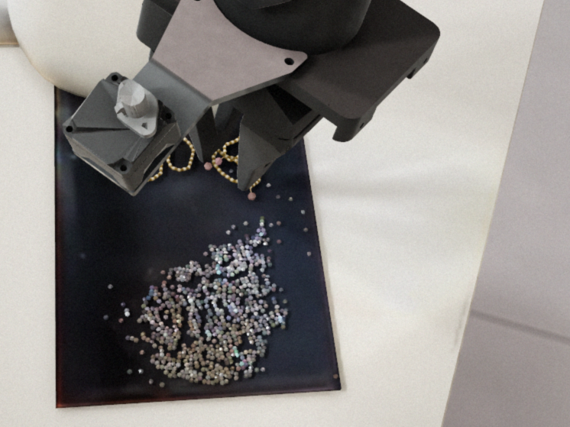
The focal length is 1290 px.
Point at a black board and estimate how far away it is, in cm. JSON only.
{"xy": [164, 237], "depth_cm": 51.8}
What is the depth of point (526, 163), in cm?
158.0
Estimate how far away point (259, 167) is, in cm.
49.2
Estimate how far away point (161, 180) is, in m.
0.535
